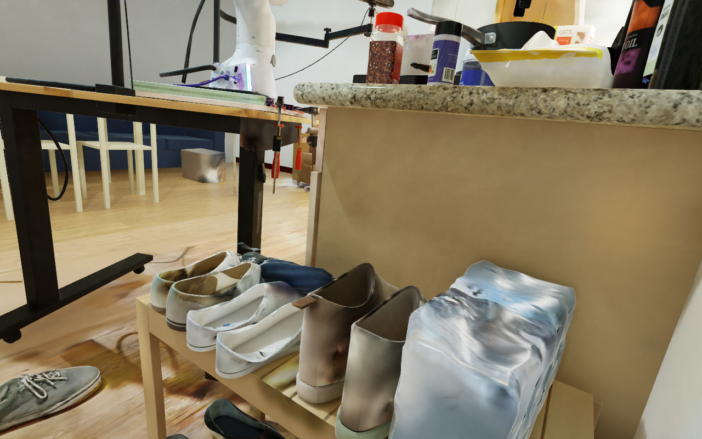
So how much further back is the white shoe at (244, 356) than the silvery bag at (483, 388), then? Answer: Around 164 mm.
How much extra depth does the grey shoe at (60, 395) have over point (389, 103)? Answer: Around 345 mm.
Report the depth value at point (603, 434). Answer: Around 493 mm.
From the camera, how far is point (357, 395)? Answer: Around 346 mm.
